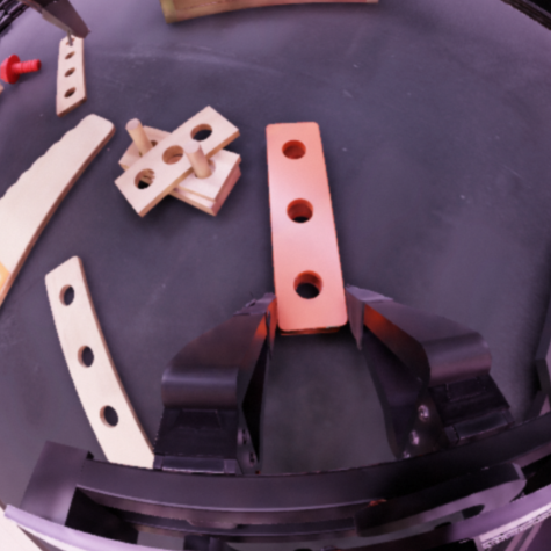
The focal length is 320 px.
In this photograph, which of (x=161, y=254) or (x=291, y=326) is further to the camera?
(x=161, y=254)

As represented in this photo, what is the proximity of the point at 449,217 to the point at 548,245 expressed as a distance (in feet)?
0.265

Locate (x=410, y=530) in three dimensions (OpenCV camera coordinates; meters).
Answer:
(0.069, 0.141, 0.121)

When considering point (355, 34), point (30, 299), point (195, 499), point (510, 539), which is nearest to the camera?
point (195, 499)

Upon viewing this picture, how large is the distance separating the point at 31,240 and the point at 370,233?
0.701 ft

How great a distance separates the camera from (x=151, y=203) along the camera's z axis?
150 millimetres

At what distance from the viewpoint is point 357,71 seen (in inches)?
7.45

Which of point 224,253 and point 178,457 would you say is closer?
point 178,457

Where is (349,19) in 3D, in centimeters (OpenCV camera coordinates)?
(6.1, -22.5, 20.7)

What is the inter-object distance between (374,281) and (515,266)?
0.094m

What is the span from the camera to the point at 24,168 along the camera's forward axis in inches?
7.43

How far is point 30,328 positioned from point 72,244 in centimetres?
6.2

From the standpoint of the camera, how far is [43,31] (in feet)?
0.820

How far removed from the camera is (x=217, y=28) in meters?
0.211

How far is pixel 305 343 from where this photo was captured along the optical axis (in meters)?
0.150

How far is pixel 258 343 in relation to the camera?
10.1 cm

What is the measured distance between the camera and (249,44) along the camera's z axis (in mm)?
202
